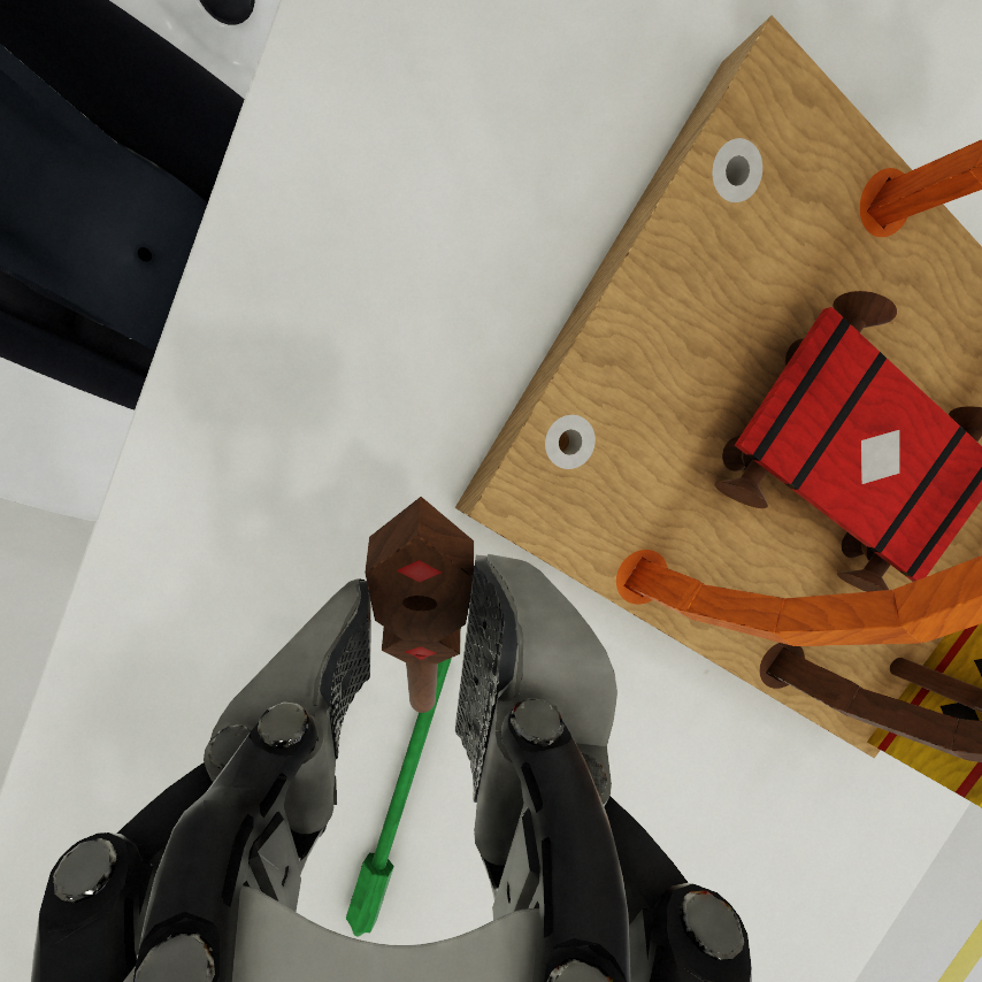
Sideways adjustment for the curved orange beam at (954, 593) in millimetres? Say it as you would aloud. -> One hundred forty millimetres to the right
Determine if the end effector, advanced 100 millimetres along its pointing direction, would still be short of the curved brown beam at (829, 690). -> No
how far is the curved orange beam at (954, 593) in front of gripper along the direction its pointing
In millimetres, please. Say it as you would aloud. -> Eight millimetres
What's the z-distance of the green rod at (375, 871) from the camera in millimetres? Say it as you would aloud. -> Two hundred eighty millimetres
For alignment with the curved brown beam at (829, 690), what lateral step should the arm take in millimetres? Say it as you would aloud. -> One hundred ninety-four millimetres to the right
